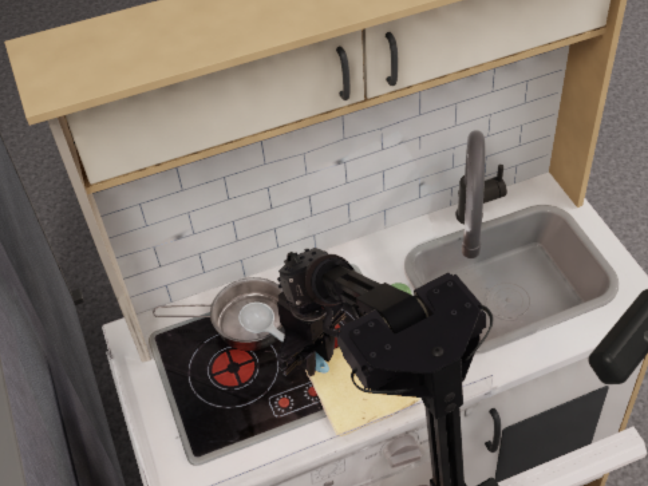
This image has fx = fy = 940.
distance from camera to pixel (x=170, y=309) in inches? Digits only.
47.0
What is the depth value of the grey spoon located at (x=255, y=320) in inches? Digits only.
43.6
Can you tell how far the oven knob located at (x=396, y=453) is from the camera in inches? Digits only.
43.3
Estimate how far the grey spoon located at (x=255, y=320) lies from the oven knob located at (x=396, y=453) in the physical scene. Use inches. Digits only.
9.0
is pixel (x=83, y=134) behind pixel (x=493, y=172) depth-wise
Return a boolean.
False
